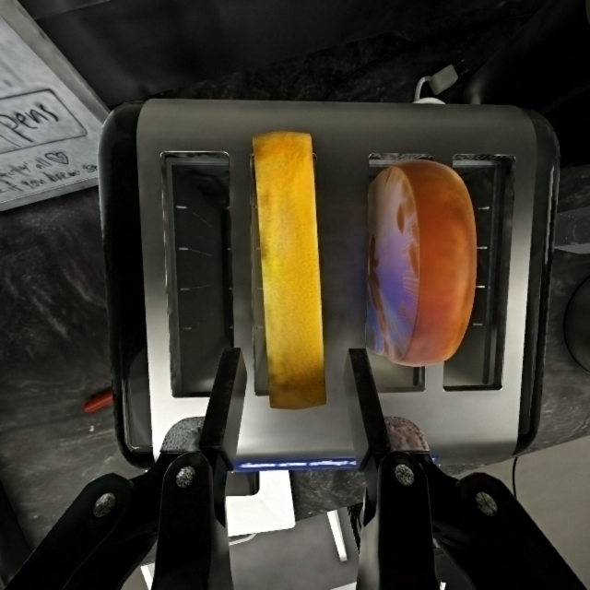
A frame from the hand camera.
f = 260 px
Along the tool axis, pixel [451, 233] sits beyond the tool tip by 2.0 cm.
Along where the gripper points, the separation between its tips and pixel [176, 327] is 4.2 cm.
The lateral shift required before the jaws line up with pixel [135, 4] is 13.3 cm left.
